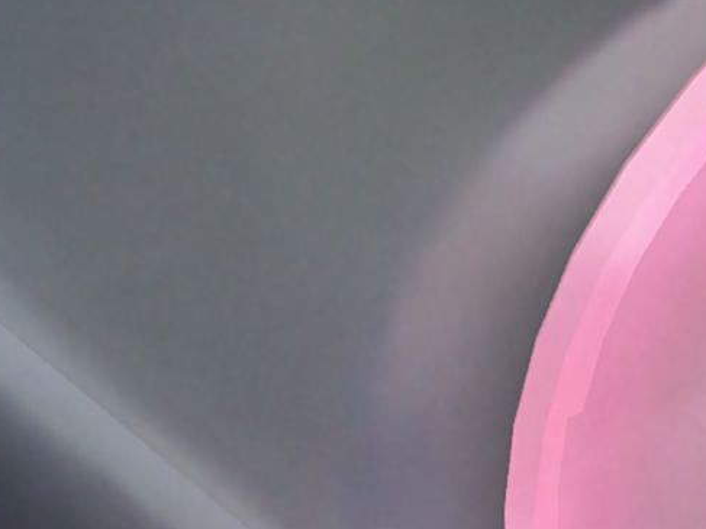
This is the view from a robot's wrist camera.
Check whether the distance from the camera to the spot at (571, 170) exceeds 9 centimetres.
yes
camera to the spot at (263, 115) distance pls
Answer in a sentence.
The spot at (263, 115) sits about 14.1 centimetres away.
Please give distance of the spot at (364, 100) from the spot at (105, 425). Tell me briefly.
Straight line: 7.7 centimetres.
nearer the camera? the spot at (312, 525) or the spot at (364, 100)
Answer in a sentence.
The spot at (364, 100) is closer to the camera.
The spot at (370, 470) is further than the spot at (511, 152) by how much? Tell me briefly.
Looks like 2.4 centimetres.
